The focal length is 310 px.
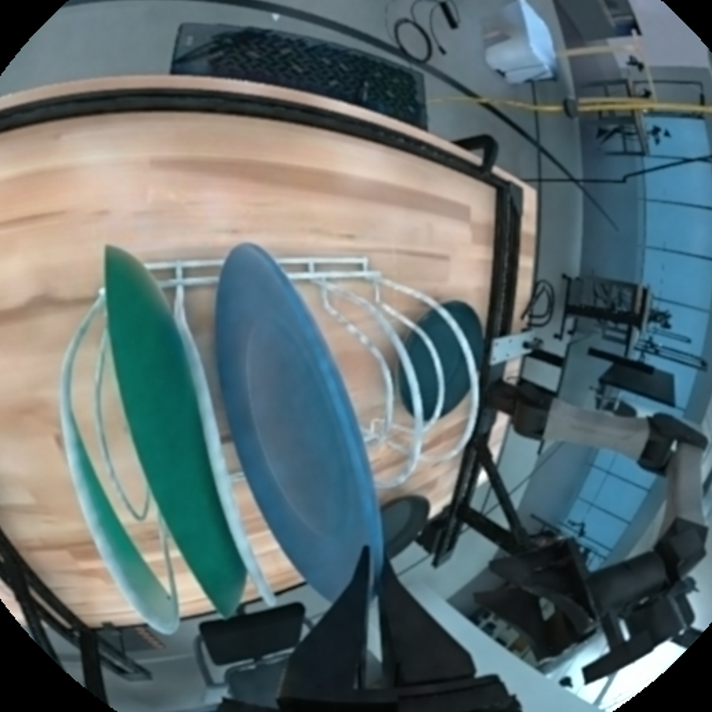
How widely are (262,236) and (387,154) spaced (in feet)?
0.643

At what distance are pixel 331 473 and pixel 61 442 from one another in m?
0.309

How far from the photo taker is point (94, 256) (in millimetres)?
202

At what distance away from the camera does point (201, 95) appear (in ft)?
0.625

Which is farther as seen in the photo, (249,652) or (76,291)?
(249,652)

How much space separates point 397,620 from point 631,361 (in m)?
1.420

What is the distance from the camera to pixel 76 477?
75 millimetres

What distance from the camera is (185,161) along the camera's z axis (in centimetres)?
22.1

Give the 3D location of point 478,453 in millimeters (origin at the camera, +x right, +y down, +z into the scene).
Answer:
(258, 210, 600)

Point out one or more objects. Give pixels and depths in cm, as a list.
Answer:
- white wire dish rack [81,482]: 7.5 cm
- green plate [163,433]: 8.5 cm
- blue plate [295,364]: 17.2 cm
- dark flat-topped stand [641,382]: 83.1 cm

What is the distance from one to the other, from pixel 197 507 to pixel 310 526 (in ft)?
0.506

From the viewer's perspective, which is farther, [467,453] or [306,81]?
[467,453]

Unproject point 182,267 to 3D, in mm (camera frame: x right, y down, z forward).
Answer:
(-166, -81, 255)

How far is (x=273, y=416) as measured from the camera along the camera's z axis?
227mm

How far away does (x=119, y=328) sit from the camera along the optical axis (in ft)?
0.276

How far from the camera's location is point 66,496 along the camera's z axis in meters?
0.225

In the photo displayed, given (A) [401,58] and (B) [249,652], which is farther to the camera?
(A) [401,58]

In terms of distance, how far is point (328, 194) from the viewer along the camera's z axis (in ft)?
1.025
